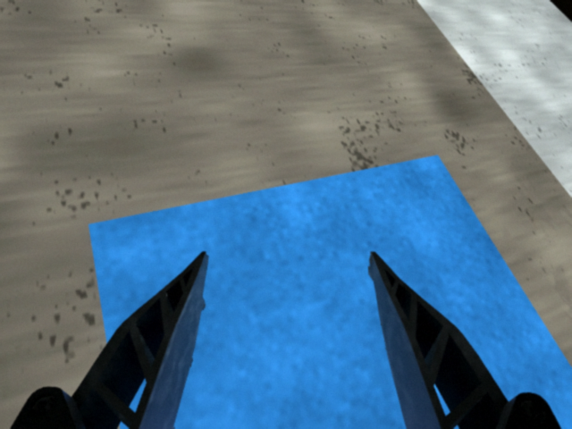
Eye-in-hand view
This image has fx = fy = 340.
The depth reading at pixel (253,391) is 20.8 cm.
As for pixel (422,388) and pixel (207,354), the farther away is pixel (207,354).
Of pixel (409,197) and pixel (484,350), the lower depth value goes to pixel (484,350).
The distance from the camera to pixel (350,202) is 29.3 cm.
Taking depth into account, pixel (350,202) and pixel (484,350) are 14.9 cm apart.
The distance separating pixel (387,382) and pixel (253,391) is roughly 8.9 cm.
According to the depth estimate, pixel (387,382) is 22.9 cm from the camera.
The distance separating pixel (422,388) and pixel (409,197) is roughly 24.3 cm.
